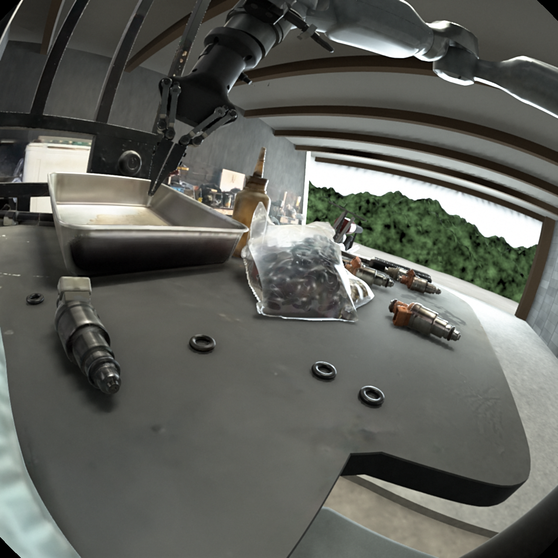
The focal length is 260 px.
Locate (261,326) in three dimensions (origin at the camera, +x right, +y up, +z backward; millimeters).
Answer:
(-12, -32, -175)

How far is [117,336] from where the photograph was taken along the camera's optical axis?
0.123m

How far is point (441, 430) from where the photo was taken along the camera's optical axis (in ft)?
0.326

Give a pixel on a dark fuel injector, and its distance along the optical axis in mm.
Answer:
(80,336), 85 mm

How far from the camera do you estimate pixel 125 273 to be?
197mm

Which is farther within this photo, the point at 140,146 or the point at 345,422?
the point at 140,146

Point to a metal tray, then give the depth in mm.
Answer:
(86, 206), 315 mm

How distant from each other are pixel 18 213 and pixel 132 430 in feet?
1.433

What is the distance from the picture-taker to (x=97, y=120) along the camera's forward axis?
1.113ft

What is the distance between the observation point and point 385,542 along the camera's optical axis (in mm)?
426

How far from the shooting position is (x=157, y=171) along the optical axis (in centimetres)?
22.7

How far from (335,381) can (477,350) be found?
181mm

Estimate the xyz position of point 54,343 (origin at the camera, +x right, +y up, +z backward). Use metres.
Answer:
(-0.115, -0.033, -0.097)

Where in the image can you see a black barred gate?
(112, 141)

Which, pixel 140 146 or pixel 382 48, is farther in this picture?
pixel 140 146

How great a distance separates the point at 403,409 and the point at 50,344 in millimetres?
186

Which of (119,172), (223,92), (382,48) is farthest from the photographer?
(119,172)

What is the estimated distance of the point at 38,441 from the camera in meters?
0.049

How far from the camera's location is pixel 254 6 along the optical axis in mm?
156

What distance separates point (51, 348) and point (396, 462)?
169mm
